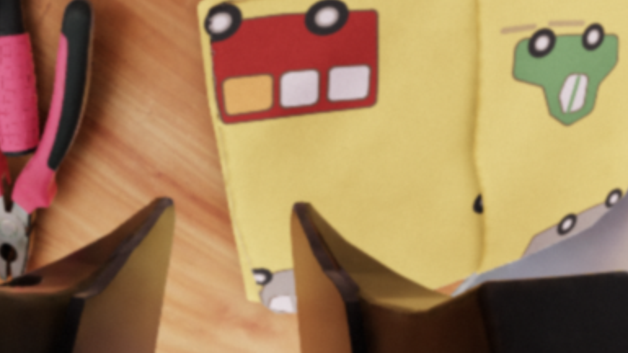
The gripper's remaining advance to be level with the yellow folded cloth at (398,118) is 7.7 centimetres.
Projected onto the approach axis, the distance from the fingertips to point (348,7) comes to 10.1 centimetres.
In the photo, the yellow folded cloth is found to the right of the gripper.
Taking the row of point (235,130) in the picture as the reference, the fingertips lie below it.
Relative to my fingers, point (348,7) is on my right.
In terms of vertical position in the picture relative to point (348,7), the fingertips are further down.
